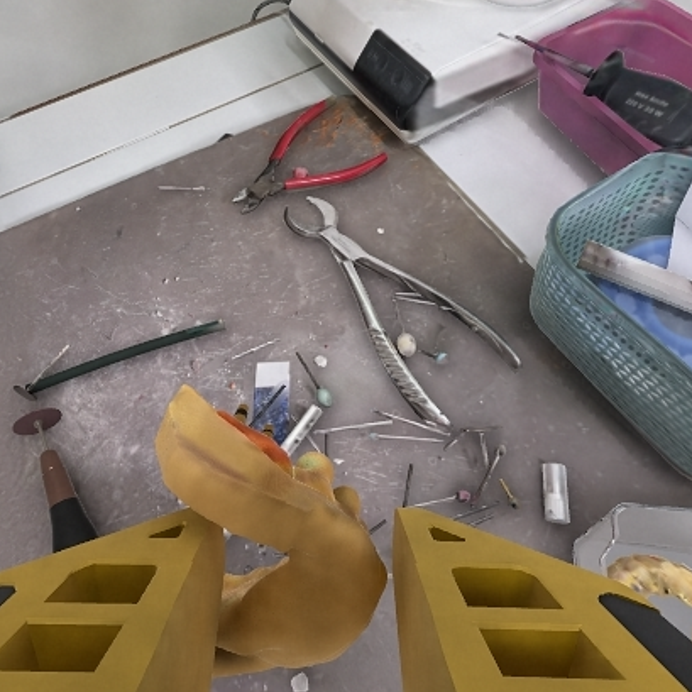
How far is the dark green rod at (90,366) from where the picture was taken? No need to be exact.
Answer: It's roughly 13 inches from the lens.
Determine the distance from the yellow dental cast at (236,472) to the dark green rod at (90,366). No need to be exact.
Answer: Straight line: 11 inches.
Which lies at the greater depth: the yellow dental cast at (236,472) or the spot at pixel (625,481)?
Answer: The spot at pixel (625,481) is further.
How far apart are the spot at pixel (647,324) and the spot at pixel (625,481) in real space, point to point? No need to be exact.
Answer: Around 3 inches, point to point.
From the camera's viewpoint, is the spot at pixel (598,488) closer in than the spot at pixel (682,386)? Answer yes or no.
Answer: No
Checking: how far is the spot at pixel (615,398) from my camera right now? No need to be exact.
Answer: The depth is 12 inches.
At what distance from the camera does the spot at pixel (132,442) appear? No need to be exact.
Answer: Somewhere near 12 inches.
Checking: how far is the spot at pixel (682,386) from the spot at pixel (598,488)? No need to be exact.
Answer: My estimate is 3 inches.
